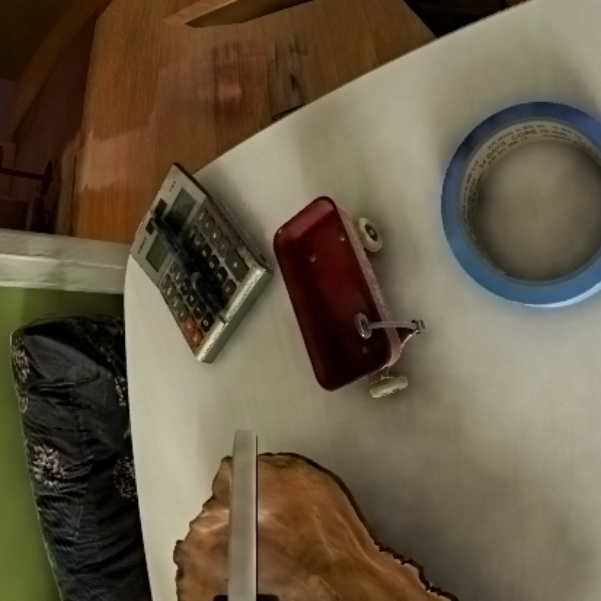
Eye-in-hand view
Question: Does the red toy wagon seen at 335,281 sit beyond the 0.5m mark from the camera?
A. Yes
B. No
Answer: B

Question: Is the distance from the camera to the spot at 162,189 greater than the distance to the white round coaster seen at 240,488?
A. Yes
B. No
Answer: A

Question: So how far away from us is the spot at 549,344 in this picture?
A. 0.023m
B. 0.047m
C. 0.097m
D. 0.197m
Answer: D

Question: Give the depth of the spot at 476,355 relative to the camera.
A. 1.241m
B. 0.699m
C. 0.222m
D. 0.394m
Answer: C

Question: Say the depth of the spot at 424,338.
A. 0.137m
B. 0.243m
C. 0.430m
Answer: B

Question: Is the gap between the camera and the spot at 419,12 smaller than 0.2m?
A. No
B. Yes
Answer: A

